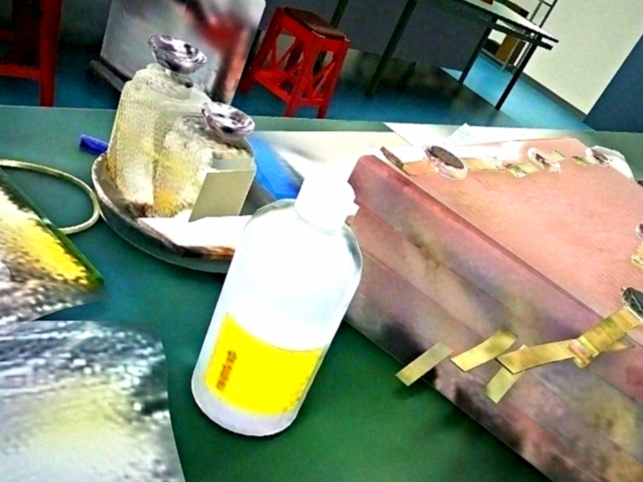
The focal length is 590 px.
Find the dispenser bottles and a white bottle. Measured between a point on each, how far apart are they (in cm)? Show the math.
Dispenser bottles: at (201, 152), depth ≈ 42.2 cm
White bottle: at (287, 300), depth ≈ 30.5 cm
Difference across the image ≈ 13.5 cm
Depth difference = 42.2 − 30.5 = 11.7 cm
Straight-line distance = √(difference across the image² + depth difference²) = √(13.5² + 11.7²) = 17.9 cm
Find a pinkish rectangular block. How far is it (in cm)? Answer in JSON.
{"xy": [462, 396], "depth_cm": 47.1}
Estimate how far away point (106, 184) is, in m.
0.482
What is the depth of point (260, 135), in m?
0.701
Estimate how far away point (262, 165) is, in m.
0.618
